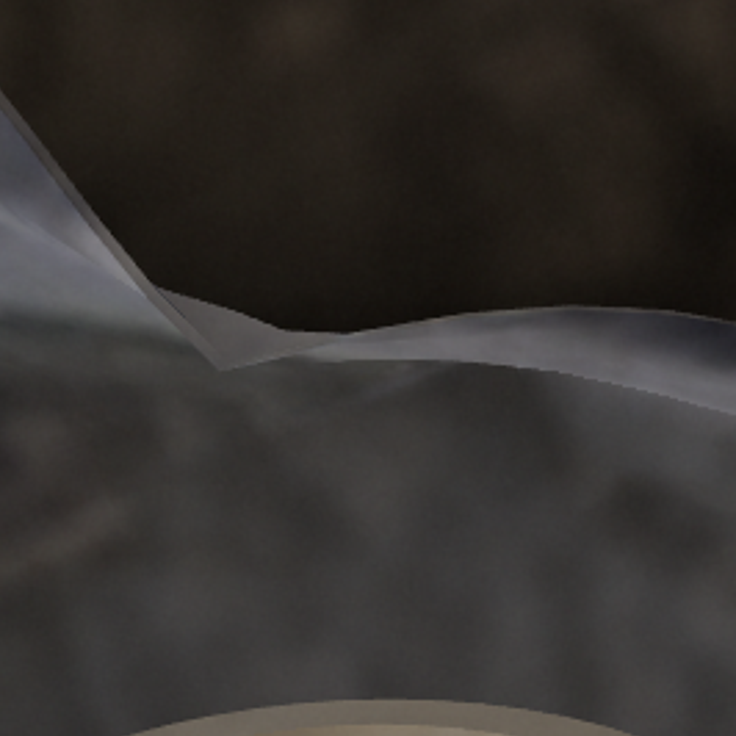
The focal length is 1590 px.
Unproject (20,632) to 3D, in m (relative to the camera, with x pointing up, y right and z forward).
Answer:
(-0.025, -0.033, 0.148)

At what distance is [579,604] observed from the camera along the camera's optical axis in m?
0.145

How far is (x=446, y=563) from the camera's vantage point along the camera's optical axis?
0.146 meters

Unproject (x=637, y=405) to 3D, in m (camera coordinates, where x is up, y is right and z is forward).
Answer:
(-0.003, 0.021, 0.125)

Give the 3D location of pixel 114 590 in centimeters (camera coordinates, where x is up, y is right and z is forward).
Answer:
(-2.1, -2.4, 14.7)

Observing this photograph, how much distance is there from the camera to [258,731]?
0.265 ft

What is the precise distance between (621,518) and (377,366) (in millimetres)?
29

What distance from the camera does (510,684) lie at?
0.147 meters

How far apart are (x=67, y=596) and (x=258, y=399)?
2.9 centimetres

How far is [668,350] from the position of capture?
86 mm

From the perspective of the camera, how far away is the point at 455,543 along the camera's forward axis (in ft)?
0.477

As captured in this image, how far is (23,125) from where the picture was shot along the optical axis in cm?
7.7

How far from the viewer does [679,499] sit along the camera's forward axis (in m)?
0.139

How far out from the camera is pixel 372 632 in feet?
0.481
